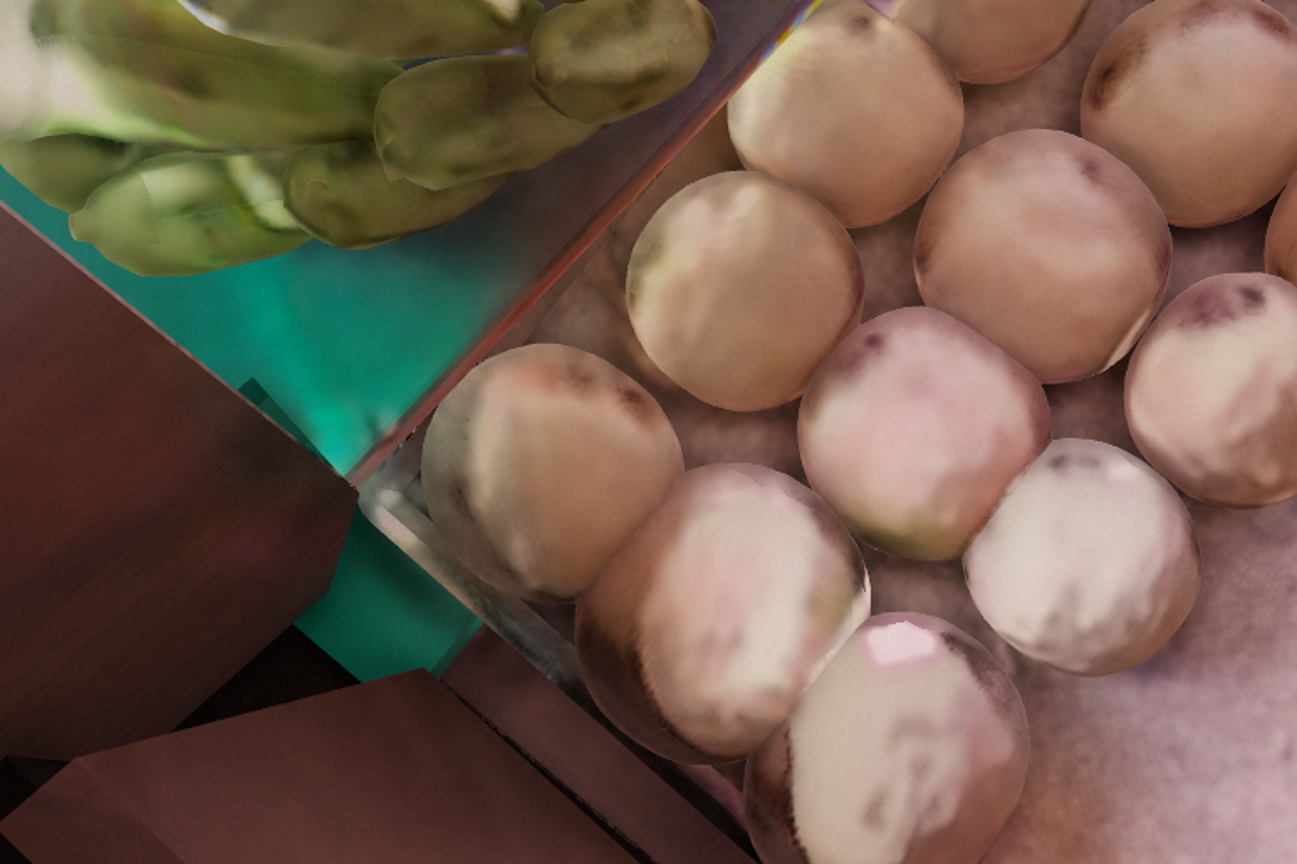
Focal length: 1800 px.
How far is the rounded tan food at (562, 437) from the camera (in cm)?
54.2
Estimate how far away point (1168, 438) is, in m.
0.54
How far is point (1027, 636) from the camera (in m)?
0.53
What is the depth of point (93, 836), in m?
0.39
